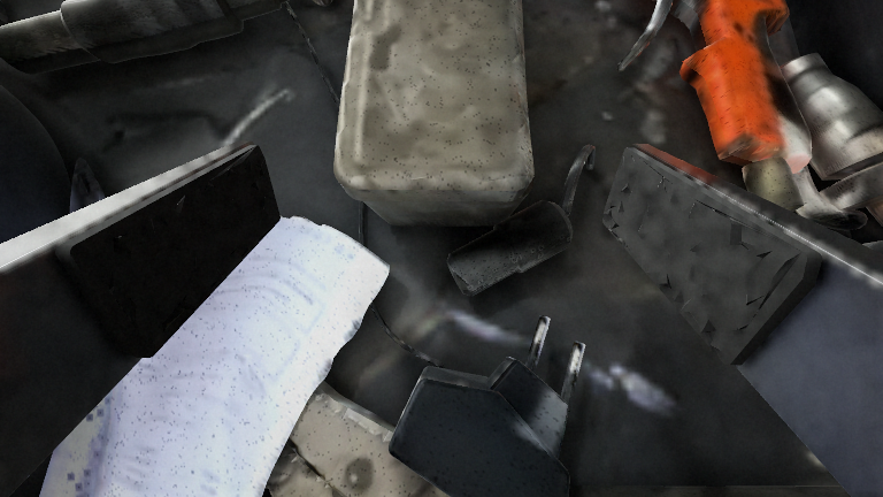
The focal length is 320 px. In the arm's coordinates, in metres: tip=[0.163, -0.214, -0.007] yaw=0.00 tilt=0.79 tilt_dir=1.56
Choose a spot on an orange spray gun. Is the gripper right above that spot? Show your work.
Orange spray gun: at (737, 59)
Spot straight below the gripper: (440, 245)
Offset right in the image ≈ 0.147 m
Offset up in the image ≈ 0.092 m
Image right, in the arm's axes = (cos(yaw), sin(yaw)) = (cos(0.00), sin(0.00)) = (1.000, 0.000)
Image up, in the arm's axes = (-sin(yaw), cos(yaw)) = (0.000, 1.000)
Move = offset right * image right + offset up * image up = 0.147 * (1.000, 0.000) + 0.092 * (0.000, 1.000) = (0.147, 0.092) m
Target = tip + move = (0.163, -0.214) + (0.147, 0.092) = (0.310, -0.122) m
Distance to move = sqrt(0.147^2 + 0.092^2) = 0.173 m
Lined up (within 0.02 m)? 0.173 >= 0.02, so no
